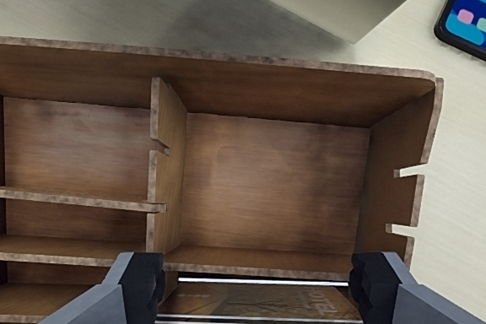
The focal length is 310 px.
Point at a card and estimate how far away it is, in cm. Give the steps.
Pixel: (232, 296)
Endpoints: (165, 298), (350, 304)
Size in pixels = √((350 - 165)² + (304 - 298)²) = 185 px
True size ≈ 8.5 cm
Depth = focal length · true size / size in pixels = 310 · 8.5 / 185 = 14.2 cm
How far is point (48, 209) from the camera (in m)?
0.171
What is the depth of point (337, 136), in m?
0.161
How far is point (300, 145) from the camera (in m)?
0.162
